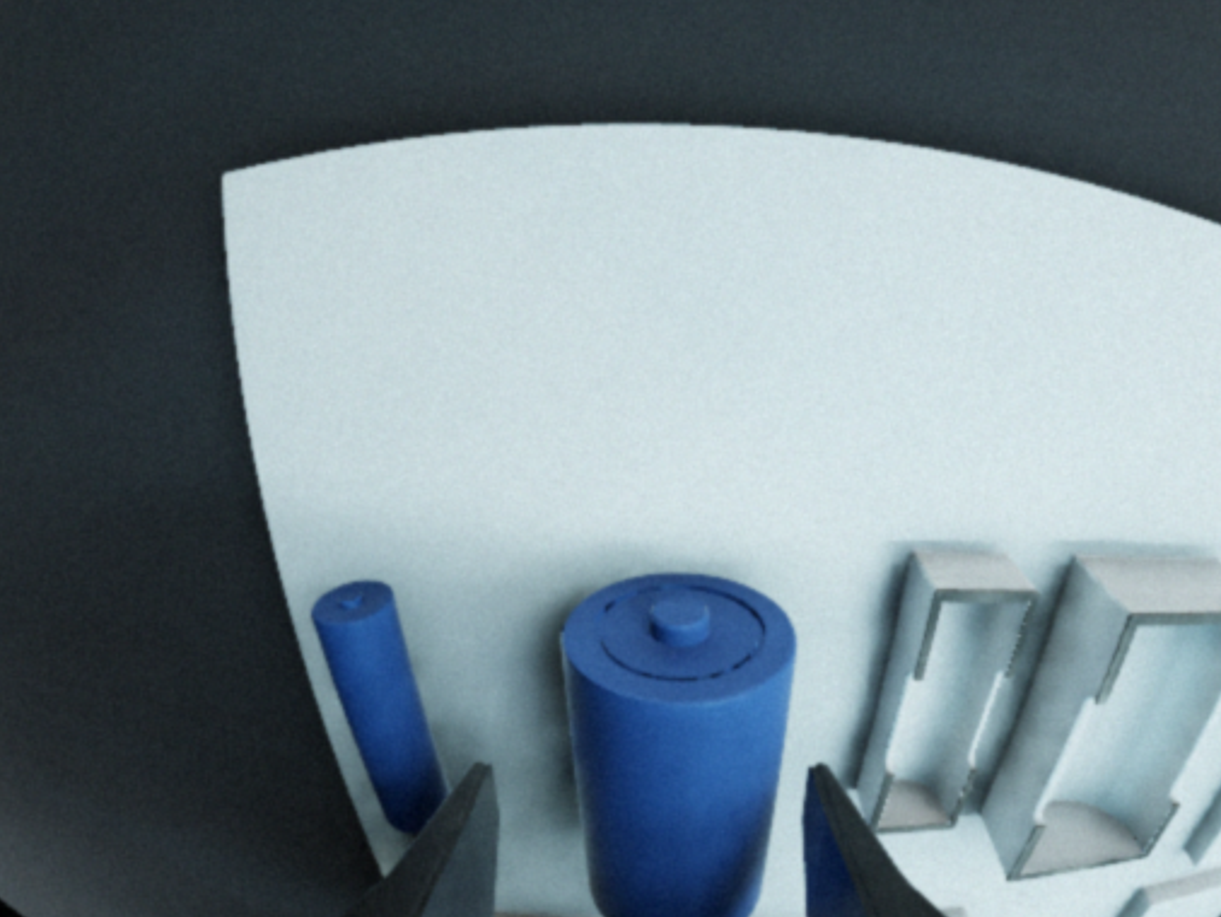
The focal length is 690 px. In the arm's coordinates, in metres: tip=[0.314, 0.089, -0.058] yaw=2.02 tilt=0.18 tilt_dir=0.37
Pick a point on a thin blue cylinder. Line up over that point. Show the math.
Thin blue cylinder: pixel (370, 664)
Going straight down, the gripper lands at: (653, 709)
Error right in the image ≈ -0.046 m
Error up in the image ≈ 0.018 m
Image right, in the arm's axes = (cos(yaw), sin(yaw)) = (cos(2.02), sin(2.02)) = (-0.434, 0.901)
Image up, in the arm's axes = (-sin(yaw), cos(yaw)) = (-0.901, -0.434)
Move = error right × image right + error up × image up = -0.046 × (-0.434, 0.901) + 0.018 × (-0.901, -0.434) = (0.004, -0.049) m
Target = tip + move = (0.314, 0.089) + (0.004, -0.049) = (0.318, 0.040) m
Distance to move = √(0.004² + (-0.049)²) = 0.049 m
Lined up before the move (within 0.02 m)? 0.049 ≥ 0.02, so no
